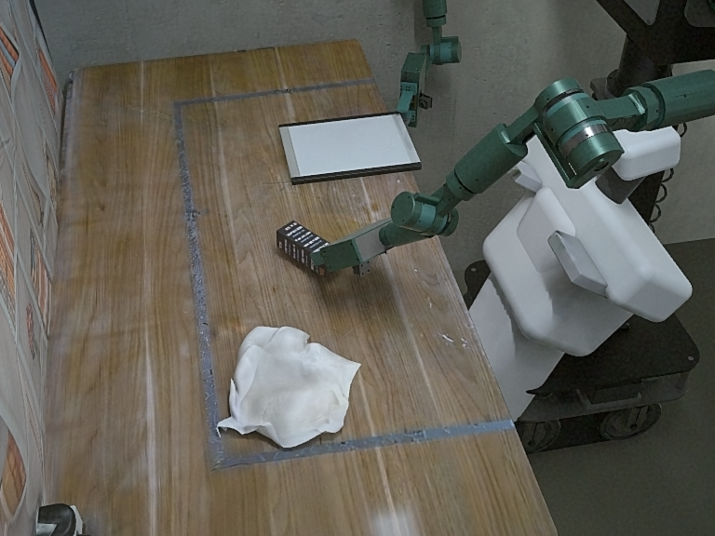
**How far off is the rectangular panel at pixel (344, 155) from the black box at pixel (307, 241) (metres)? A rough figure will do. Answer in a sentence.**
Going straight from the black box at pixel (307, 241) to the rectangular panel at pixel (344, 155) covers 0.3 metres.

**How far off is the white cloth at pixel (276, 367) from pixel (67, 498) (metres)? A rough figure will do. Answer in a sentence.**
Going straight from pixel (67, 498) to the white cloth at pixel (276, 367) covers 0.4 metres.

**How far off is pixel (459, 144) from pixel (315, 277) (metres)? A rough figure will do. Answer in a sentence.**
Going straight from pixel (315, 277) to pixel (459, 144) covers 1.1 metres.

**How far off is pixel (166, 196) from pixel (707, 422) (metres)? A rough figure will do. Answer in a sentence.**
Going straight from pixel (707, 422) to pixel (166, 196) covers 1.6 metres.

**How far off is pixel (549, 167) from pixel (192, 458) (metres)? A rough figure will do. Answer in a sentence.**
Going straight from pixel (192, 458) to pixel (549, 167) covers 1.0 metres.

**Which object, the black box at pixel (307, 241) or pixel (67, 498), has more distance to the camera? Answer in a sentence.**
Of the black box at pixel (307, 241) and pixel (67, 498), the camera is farther from the black box at pixel (307, 241).

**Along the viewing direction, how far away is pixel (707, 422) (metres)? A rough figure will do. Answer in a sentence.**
The camera is separated from pixel (707, 422) by 2.5 metres.

